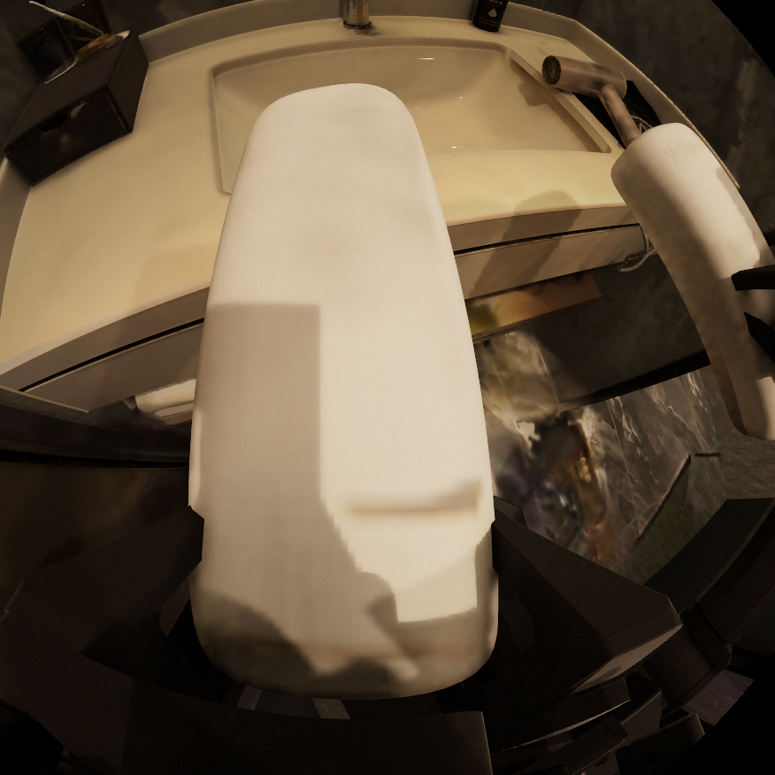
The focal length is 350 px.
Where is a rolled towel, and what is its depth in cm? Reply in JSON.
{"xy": [394, 594], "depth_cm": 6.0}
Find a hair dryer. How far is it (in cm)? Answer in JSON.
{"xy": [600, 88], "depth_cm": 34.5}
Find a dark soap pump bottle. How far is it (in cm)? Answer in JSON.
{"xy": [496, 6], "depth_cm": 37.6}
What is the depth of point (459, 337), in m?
0.084
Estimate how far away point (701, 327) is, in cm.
15.1
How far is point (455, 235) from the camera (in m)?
0.308
